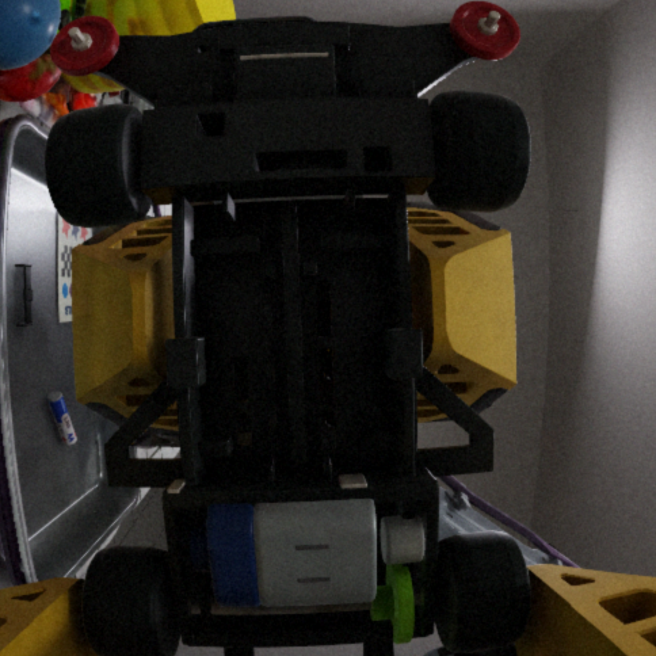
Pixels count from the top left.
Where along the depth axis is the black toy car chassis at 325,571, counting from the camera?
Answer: 7.5 cm or so.
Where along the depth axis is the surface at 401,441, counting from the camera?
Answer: Depth: 8.3 cm.
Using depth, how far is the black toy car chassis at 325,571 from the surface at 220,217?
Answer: approx 6.2 cm
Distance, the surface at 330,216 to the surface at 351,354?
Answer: ~2.5 cm
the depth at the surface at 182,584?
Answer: Depth: 7.8 cm.
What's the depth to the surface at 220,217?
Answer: Close to 8.9 cm.
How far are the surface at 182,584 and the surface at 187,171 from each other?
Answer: Close to 6.8 cm.
